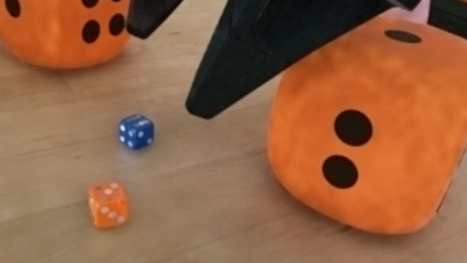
width across the tiny blue die at [136, 130] = 1.8 cm
grip width for the tiny orange die at [109, 201] = 1.7 cm
the large orange die at [379, 125] or the tiny blue die at [136, 130] farther away = the tiny blue die
